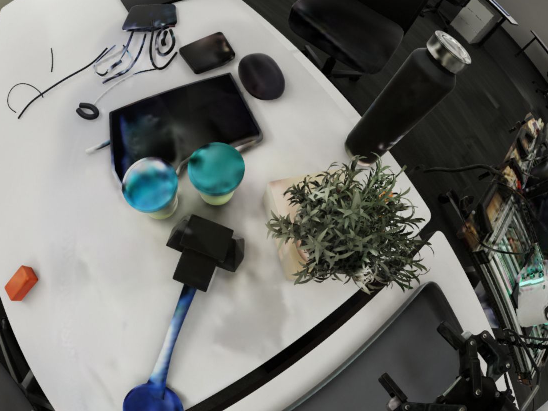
How far away does the black flat box at pixel (195, 55) sit from the point where this was shot?

45.6cm

Give me the direct distance from the black flask at pixel (385, 117) to the black flat box at pixel (195, 55).

37.4cm

What's the z-distance of the black flask at pixel (385, 117) from the camera?

34.2cm

Is it the case that the potted plant at pixel (332, 240) is closer to the camera than the spot at (315, 314)? (Y/N)

Y

Let me know the depth of the spot at (133, 69).

44.0cm

Which of the spot at (261, 149) and the spot at (323, 96) is the camera farther from?

the spot at (323, 96)

How far away does the spot at (147, 270) sit from the point where this was shot?

33.7cm

